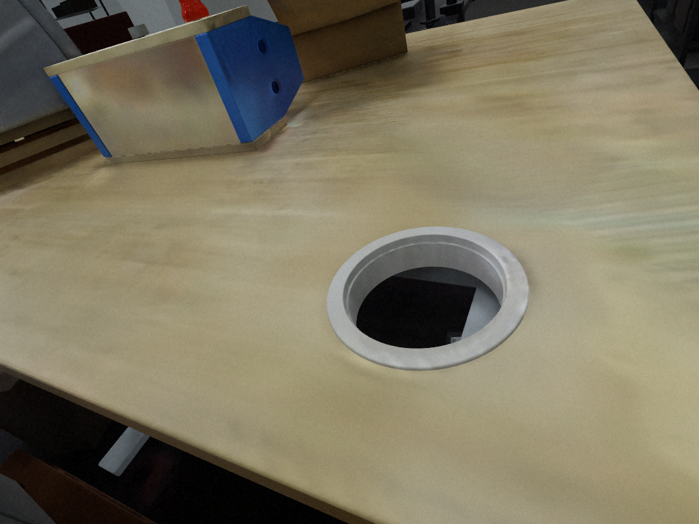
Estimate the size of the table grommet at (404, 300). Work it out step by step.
Real size ≈ 9.1 cm
Edge pixels: (326, 307), (529, 290)
Apparent size = sqrt((529 - 326)^2 + (307 - 290)^2) = 204 px
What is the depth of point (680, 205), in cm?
17.7
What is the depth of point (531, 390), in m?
0.127
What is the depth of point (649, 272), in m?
0.152
